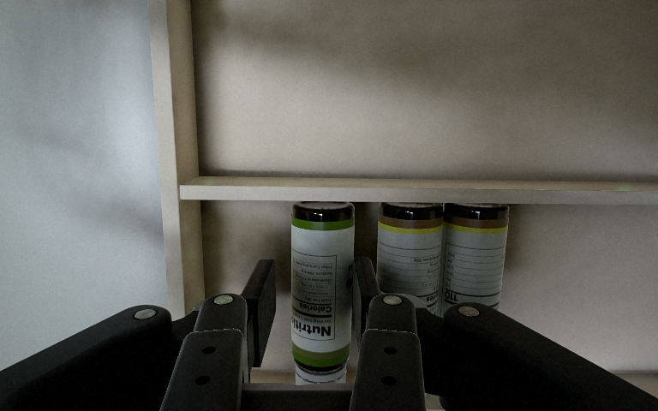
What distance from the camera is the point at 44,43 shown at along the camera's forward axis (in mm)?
148

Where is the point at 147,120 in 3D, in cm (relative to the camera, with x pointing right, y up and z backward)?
(-7.1, 3.3, -15.5)

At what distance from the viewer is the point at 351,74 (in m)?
0.15

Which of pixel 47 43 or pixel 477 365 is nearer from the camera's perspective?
pixel 477 365

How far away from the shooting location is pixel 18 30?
5.80 inches

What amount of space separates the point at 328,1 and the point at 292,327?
0.12 metres

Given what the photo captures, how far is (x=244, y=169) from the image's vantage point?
0.15 meters

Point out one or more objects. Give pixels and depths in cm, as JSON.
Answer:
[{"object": "white bottle", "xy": [318, 300], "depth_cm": 14.1}]

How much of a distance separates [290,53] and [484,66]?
0.239 ft

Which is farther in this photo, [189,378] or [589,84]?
[589,84]

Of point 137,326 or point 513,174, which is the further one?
point 513,174

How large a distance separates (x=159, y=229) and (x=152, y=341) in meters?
0.08

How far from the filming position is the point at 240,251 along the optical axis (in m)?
0.16

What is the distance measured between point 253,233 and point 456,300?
0.08 meters

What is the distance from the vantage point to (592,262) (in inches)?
6.52

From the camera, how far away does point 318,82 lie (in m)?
0.15

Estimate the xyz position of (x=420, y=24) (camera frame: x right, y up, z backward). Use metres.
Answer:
(0.034, 0.067, -0.146)

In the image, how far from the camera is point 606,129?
0.508ft
